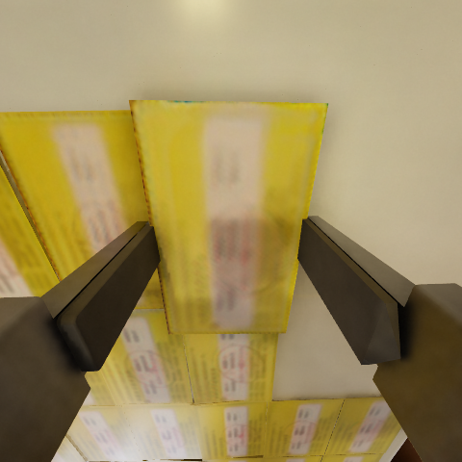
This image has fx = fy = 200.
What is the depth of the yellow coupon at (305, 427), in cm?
16.2
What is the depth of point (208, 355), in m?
0.120
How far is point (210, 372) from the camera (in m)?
0.127
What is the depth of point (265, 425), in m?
0.158
